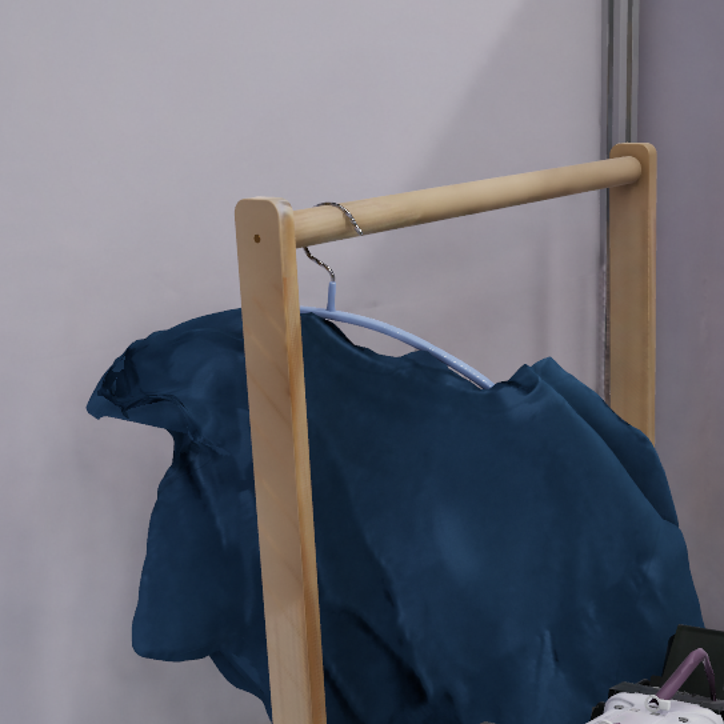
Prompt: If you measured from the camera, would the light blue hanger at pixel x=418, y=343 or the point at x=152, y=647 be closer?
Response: light blue hanger at pixel x=418, y=343

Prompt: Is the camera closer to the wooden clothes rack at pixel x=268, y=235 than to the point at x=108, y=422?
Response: Yep.

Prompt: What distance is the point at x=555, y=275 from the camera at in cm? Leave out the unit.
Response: 135.0

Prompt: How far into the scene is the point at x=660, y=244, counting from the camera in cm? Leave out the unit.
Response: 134.3

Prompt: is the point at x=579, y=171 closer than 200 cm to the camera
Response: Yep.

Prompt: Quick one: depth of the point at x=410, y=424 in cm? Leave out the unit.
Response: 90.0

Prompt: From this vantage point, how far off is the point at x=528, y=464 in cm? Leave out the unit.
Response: 85.6

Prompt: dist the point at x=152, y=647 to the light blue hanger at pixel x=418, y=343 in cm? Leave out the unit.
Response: 37.5

